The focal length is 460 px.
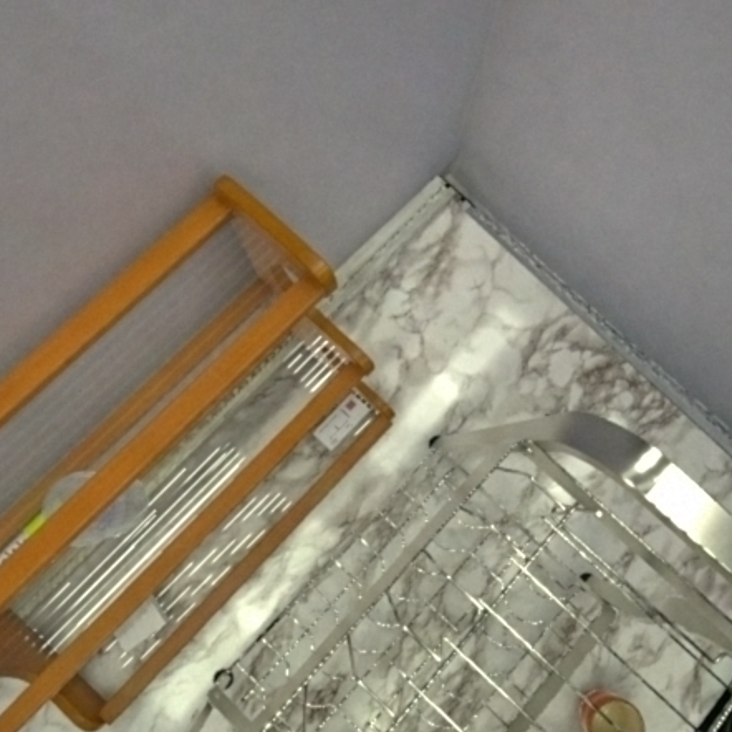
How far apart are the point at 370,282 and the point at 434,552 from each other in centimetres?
36.9

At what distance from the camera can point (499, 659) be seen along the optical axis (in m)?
0.528

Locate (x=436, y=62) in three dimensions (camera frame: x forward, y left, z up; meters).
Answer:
(0.463, -0.072, 0.281)

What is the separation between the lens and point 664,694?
51.7cm

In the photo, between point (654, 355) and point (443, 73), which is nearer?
point (443, 73)

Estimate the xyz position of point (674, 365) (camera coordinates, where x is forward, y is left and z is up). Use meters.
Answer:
(0.634, -0.450, -0.005)

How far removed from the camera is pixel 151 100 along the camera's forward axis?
26.7 cm

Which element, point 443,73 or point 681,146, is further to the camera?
point 443,73

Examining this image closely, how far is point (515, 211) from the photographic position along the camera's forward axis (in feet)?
2.189

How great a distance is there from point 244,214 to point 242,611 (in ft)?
1.518

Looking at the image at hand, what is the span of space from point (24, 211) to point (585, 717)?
0.687 m

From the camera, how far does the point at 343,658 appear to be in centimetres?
53.0

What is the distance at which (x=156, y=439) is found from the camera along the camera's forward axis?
30.1cm

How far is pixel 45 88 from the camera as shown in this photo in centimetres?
22.5

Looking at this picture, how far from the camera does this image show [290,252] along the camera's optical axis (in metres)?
0.316

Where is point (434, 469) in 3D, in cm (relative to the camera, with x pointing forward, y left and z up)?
(58.4, -9.5, -14.1)

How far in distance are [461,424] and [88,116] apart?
48.3 centimetres

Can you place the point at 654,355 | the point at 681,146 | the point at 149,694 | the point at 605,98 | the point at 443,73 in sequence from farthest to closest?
the point at 654,355 → the point at 149,694 → the point at 443,73 → the point at 605,98 → the point at 681,146

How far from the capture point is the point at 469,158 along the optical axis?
669 millimetres

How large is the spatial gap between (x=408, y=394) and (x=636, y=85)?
1.281 feet

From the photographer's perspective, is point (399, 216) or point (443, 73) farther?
point (399, 216)

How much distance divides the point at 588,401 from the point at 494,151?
1.162 feet

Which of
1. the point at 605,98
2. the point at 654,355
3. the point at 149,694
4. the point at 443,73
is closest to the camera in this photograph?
the point at 605,98
